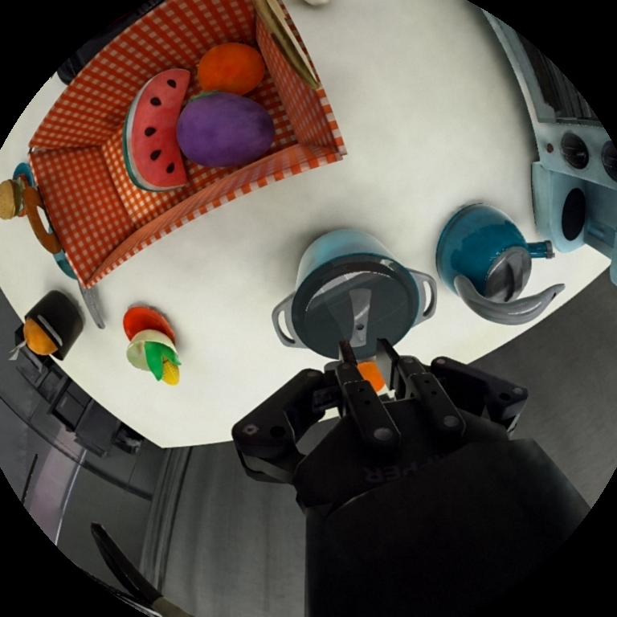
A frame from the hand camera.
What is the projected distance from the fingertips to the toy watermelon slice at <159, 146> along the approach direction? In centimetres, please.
1.7 centimetres
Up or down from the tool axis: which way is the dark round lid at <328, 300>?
up
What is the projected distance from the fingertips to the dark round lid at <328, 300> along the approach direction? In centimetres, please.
2.6 centimetres
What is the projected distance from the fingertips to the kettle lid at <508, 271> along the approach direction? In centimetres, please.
3.0 centimetres
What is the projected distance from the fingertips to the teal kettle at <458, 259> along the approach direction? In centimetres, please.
6.6 centimetres
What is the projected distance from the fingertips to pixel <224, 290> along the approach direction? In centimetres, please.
12.2 centimetres
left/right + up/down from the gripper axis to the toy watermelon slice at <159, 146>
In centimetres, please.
16.9 centimetres to the left and 17.3 centimetres up
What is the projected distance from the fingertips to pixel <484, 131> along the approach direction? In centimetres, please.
5.4 centimetres
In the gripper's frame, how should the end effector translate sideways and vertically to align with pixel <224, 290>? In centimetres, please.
14.5 centimetres to the left and 2.4 centimetres up
